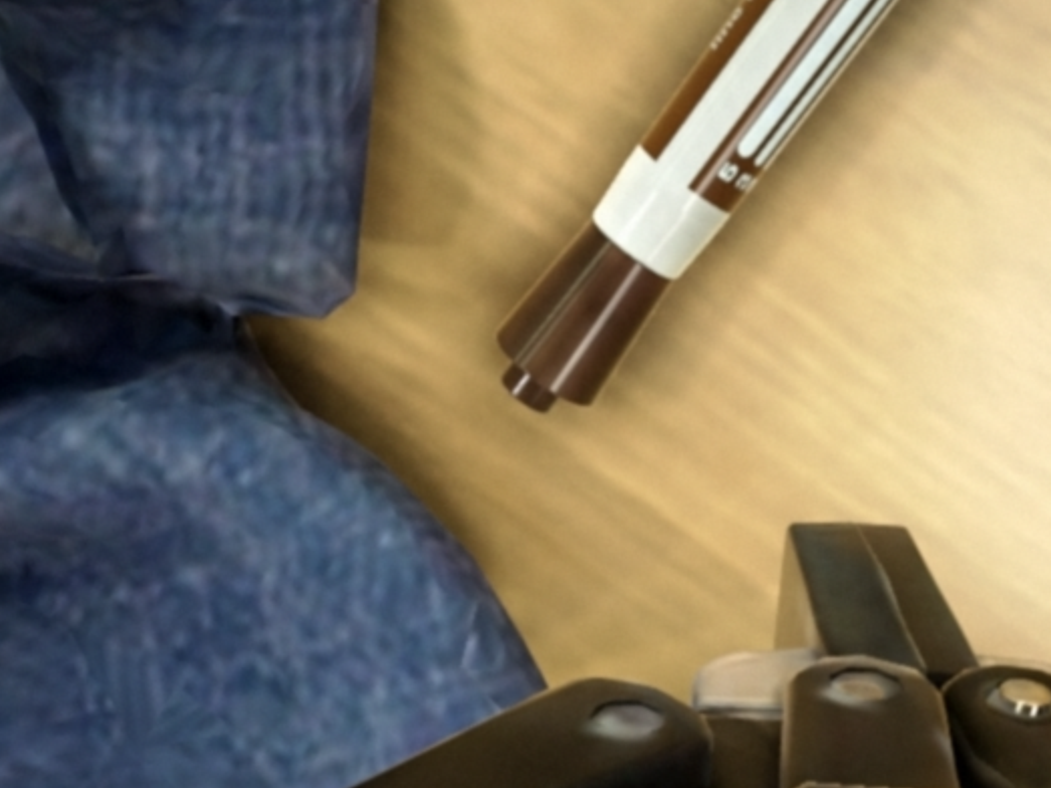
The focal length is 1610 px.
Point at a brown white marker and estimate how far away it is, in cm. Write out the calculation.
Position in the image: (834, 11)
Edges: (735, 9), (831, 84)
Span in pixels = √((831 - 735)² + (84 - 9)²) = 122 px
True span ≈ 1.7 cm
Depth = focal length · true span / span in pixels = 1610 · 1.7 / 122 = 22.4 cm
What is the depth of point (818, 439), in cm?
26.0
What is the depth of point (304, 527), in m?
0.237
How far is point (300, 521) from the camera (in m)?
0.237
